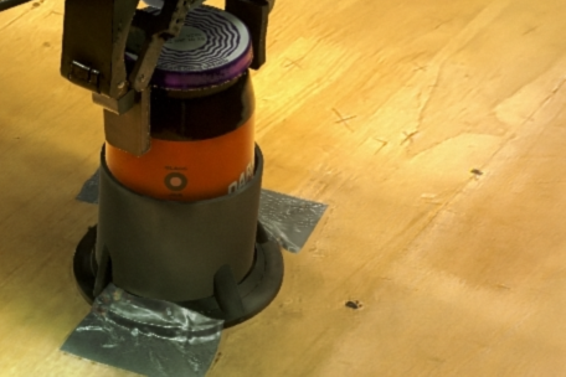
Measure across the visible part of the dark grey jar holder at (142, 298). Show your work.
True size ≈ 10.5 cm
Edges: (77, 245), (284, 267)
Size in pixels = sqrt((284 - 77)^2 + (267 - 245)^2) = 208 px
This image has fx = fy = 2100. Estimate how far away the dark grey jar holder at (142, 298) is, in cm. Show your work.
Depth = focal length * true size / size in pixels = 2100 * 10.5 / 208 = 106.0 cm
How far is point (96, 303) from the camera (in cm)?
102.3
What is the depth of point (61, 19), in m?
1.264
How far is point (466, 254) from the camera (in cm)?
106.7
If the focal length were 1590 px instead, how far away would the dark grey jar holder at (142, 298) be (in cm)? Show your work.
Depth = focal length * true size / size in pixels = 1590 * 10.5 / 208 = 80.3 cm
